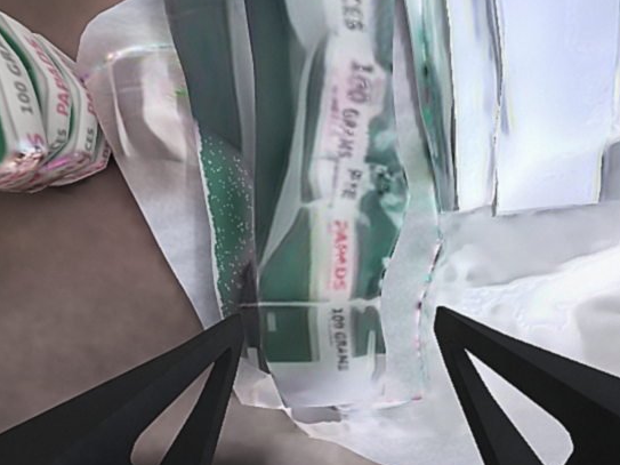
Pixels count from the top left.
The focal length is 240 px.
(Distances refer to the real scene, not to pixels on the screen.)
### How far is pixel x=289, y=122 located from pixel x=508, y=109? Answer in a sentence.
The distance from pixel x=289, y=122 to pixel x=508, y=109 is 16.4 cm.

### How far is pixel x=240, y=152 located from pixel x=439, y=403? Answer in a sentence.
The distance from pixel x=240, y=152 to pixel x=439, y=403 is 25.2 cm.

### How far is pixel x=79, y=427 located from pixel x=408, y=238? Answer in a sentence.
The distance from pixel x=79, y=427 to pixel x=408, y=238 is 18.6 cm.

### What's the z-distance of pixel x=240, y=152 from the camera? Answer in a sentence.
The camera's distance to pixel x=240, y=152 comes out to 15.5 cm.

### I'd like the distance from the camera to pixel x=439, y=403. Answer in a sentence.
The z-distance from the camera to pixel x=439, y=403 is 19.4 cm.

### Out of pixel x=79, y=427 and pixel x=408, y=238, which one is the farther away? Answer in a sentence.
Of pixel x=79, y=427 and pixel x=408, y=238, the more remote from the camera is pixel x=408, y=238.

